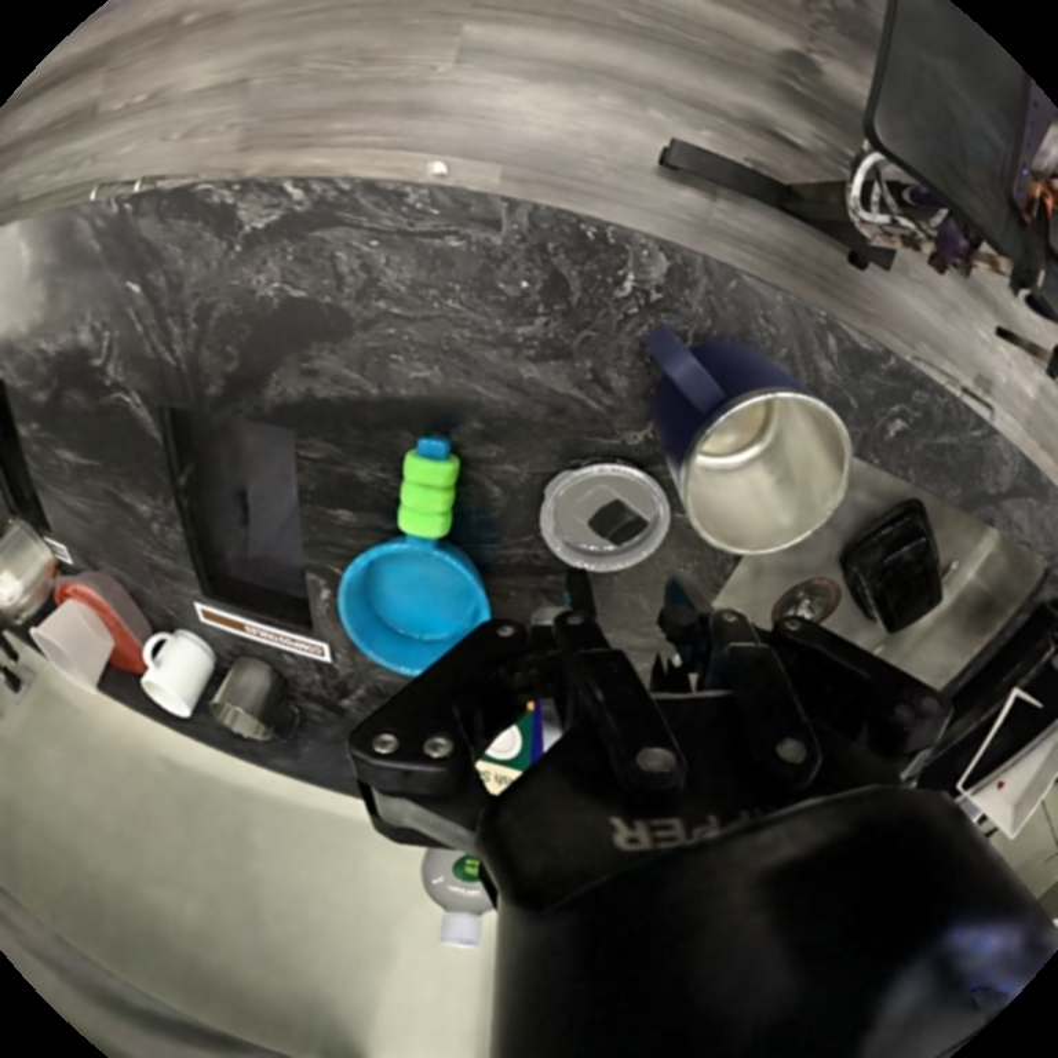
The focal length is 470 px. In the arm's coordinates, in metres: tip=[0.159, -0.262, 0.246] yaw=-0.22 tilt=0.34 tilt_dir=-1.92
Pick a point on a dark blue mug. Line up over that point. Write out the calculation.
Dark blue mug: at (737, 498)
Going straight down, the gripper lands at: (598, 422)
Gap right in the image ~ 0.084 m
Gap up in the image ~ -0.019 m
Image right, in the arm's axes = (cos(yaw), sin(yaw)) = (cos(-0.22), sin(-0.22)) = (0.976, -0.218)
Image up, in the arm's axes = (-sin(yaw), cos(yaw)) = (0.218, 0.976)
Move = gap right * image right + gap up * image up = 0.084 * (0.976, -0.218) + (-0.019) * (0.218, 0.976) = (0.078, -0.037) m
Target = tip + move = (0.159, -0.262) + (0.078, -0.037) = (0.237, -0.299) m
Distance to move = sqrt(0.078**2 + (-0.037)**2) = 0.086 m
Lined up to begin with (within 0.02 m)? 0.086 >= 0.02, so no
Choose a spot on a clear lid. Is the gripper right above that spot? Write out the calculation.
Clear lid: at (613, 506)
Going straight down, the gripper lands at: (598, 422)
Gap right in the image ~ 0.015 m
Gap up in the image ~ -0.058 m
Image right, in the arm's axes = (cos(yaw), sin(yaw)) = (cos(-0.22), sin(-0.22)) = (0.976, -0.218)
Image up, in the arm's axes = (-sin(yaw), cos(yaw)) = (0.218, 0.976)
Move = gap right * image right + gap up * image up = 0.015 * (0.976, -0.218) + (-0.058) * (0.218, 0.976) = (0.002, -0.060) m
Target = tip + move = (0.159, -0.262) + (0.002, -0.060) = (0.161, -0.322) m
Distance to move = sqrt(0.002**2 + (-0.060)**2) = 0.060 m
Lined up (within 0.02 m)? 0.060 >= 0.02, so no
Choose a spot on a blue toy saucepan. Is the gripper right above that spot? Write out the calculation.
Blue toy saucepan: at (423, 609)
Going straight down, the gripper lands at: (598, 422)
Gap right in the image ~ -0.129 m
Gap up in the image ~ -0.161 m
Image right, in the arm's axes = (cos(yaw), sin(yaw)) = (cos(-0.22), sin(-0.22)) = (0.976, -0.218)
Image up, in the arm's axes = (-sin(yaw), cos(yaw)) = (0.218, 0.976)
Move = gap right * image right + gap up * image up = -0.129 * (0.976, -0.218) + (-0.161) * (0.218, 0.976) = (-0.161, -0.129) m
Target = tip + move = (0.159, -0.262) + (-0.161, -0.129) = (-0.002, -0.391) m
Distance to move = sqrt((-0.161)**2 + (-0.129)**2) = 0.206 m
Lined up (within 0.02 m)? 0.206 >= 0.02, so no
